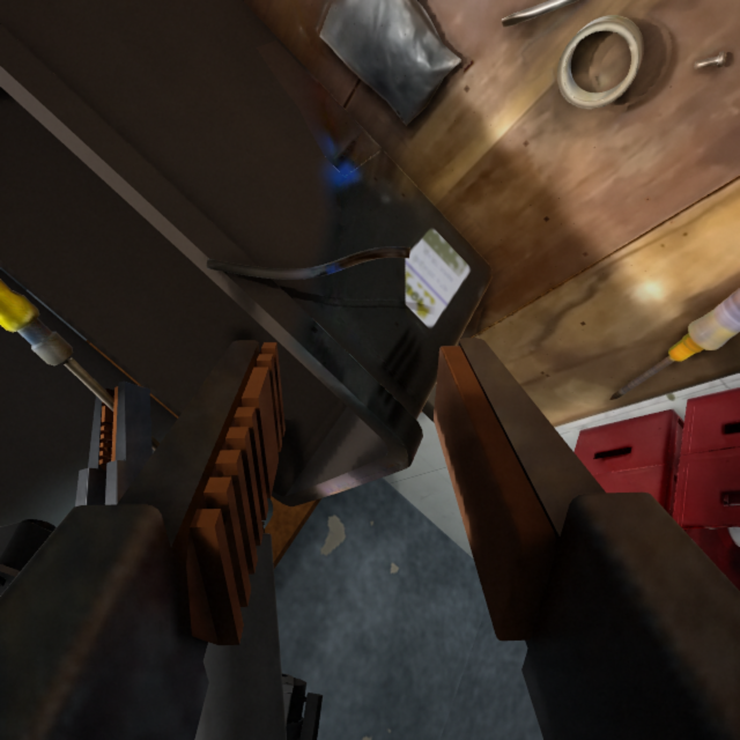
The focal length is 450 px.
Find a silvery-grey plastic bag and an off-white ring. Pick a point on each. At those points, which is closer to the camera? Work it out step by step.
Silvery-grey plastic bag: pixel (413, 44), depth ≈ 28.1 cm
Off-white ring: pixel (636, 39), depth ≈ 22.6 cm
Comparison: 22.6 < 28.1
Answer: off-white ring
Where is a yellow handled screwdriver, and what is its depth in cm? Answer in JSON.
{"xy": [29, 323], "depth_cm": 18.7}
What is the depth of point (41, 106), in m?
0.210
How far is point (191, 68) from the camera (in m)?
0.274
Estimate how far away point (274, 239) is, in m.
0.260
